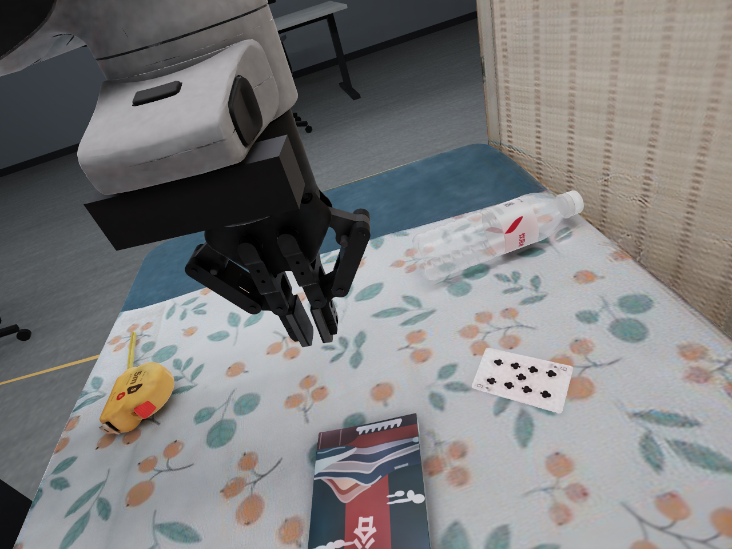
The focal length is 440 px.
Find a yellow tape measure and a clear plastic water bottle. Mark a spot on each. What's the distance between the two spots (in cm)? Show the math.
Yellow tape measure: pixel (141, 394), depth ~ 49.9 cm
Clear plastic water bottle: pixel (489, 227), depth ~ 54.7 cm
Gap in the image plane ~ 45.0 cm
Depth gap = 54.7 - 49.9 = 4.8 cm
Straight-line distance = sqrt(gap in the image plane**2 + depth gap**2) = sqrt(45.0**2 + 4.8**2) = 45.3 cm
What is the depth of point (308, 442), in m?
0.441
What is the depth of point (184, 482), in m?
0.441
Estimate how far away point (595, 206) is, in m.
0.776
